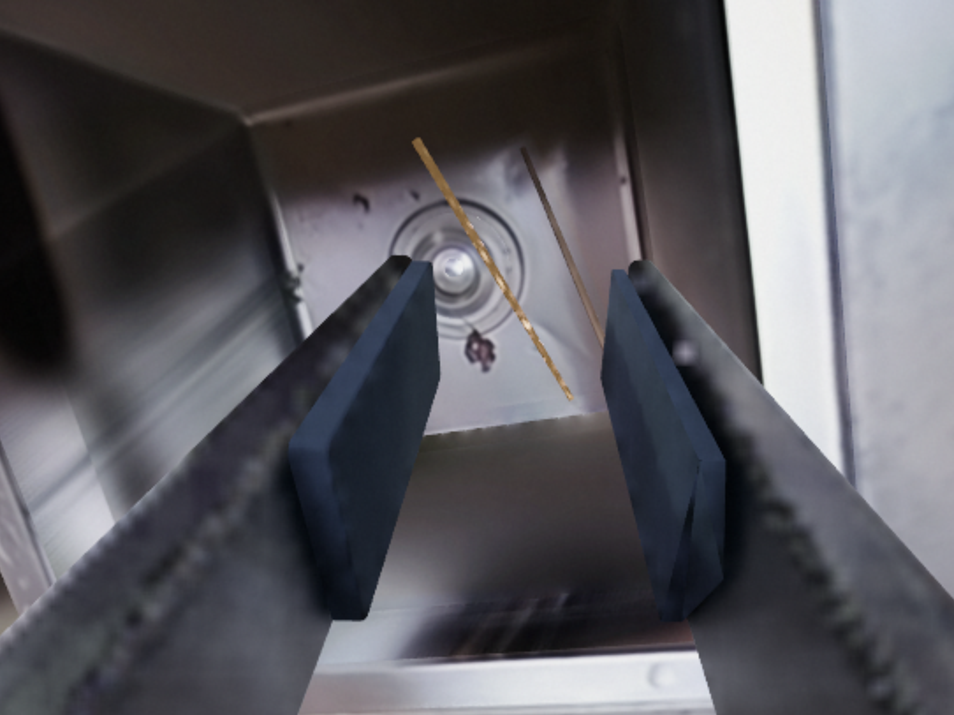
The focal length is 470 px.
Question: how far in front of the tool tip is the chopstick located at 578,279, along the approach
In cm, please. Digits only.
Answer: 26.6

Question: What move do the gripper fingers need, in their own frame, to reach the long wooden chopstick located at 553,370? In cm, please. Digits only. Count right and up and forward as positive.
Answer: [2.1, -16.5, 24.7]

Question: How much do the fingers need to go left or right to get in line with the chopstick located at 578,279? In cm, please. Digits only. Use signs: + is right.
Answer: 3.9

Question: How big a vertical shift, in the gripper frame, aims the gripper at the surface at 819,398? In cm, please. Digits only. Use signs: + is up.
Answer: -5.8

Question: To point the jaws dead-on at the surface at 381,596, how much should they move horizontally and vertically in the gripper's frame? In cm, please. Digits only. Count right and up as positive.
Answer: [-7.3, -19.4]

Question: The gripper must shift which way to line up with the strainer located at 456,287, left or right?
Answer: left

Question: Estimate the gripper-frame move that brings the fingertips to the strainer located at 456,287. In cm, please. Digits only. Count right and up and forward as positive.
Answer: [-5.6, -10.7, 27.7]

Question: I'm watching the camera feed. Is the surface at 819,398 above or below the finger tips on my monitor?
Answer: below

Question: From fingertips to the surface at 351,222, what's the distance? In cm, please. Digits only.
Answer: 34.0

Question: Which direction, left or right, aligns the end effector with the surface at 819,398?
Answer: right

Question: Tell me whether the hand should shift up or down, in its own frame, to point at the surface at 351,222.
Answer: down

